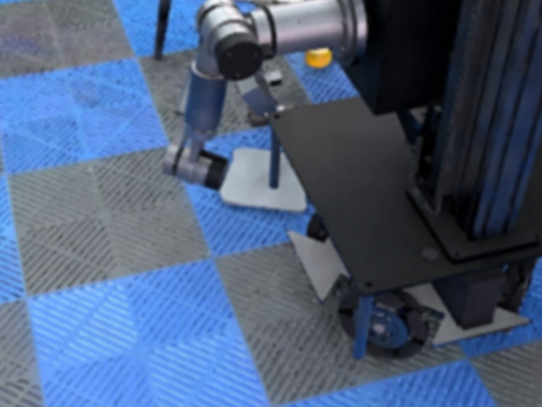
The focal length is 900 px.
- the surface at (117, 242) depth from viewpoint: 6.4 ft
- the surface at (307, 294) camera distance: 6.1 ft
- depth order the surface at (489, 47) vs the surface at (76, 183) - farther: the surface at (76, 183)
- d(the surface at (307, 294), the surface at (489, 47)): 2.4 ft
